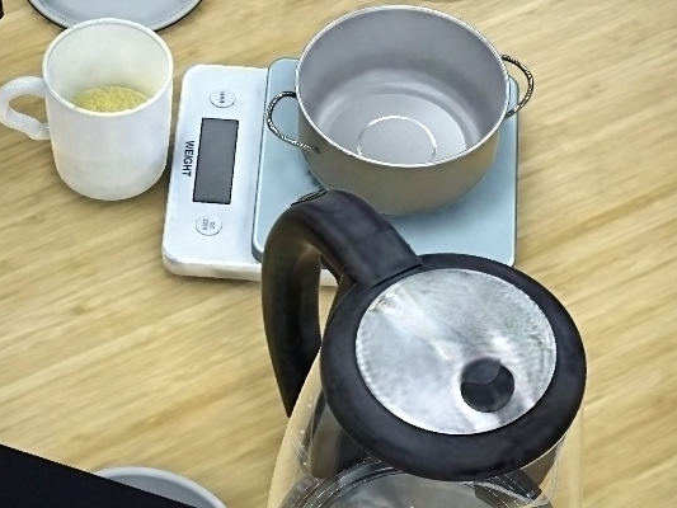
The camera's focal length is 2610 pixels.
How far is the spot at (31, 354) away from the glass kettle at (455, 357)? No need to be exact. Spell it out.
one foot
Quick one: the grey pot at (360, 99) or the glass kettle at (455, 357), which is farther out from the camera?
the grey pot
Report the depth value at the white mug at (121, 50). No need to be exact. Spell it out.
five feet
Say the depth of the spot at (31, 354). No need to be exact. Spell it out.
five feet
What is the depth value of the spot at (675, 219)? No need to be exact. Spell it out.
five feet
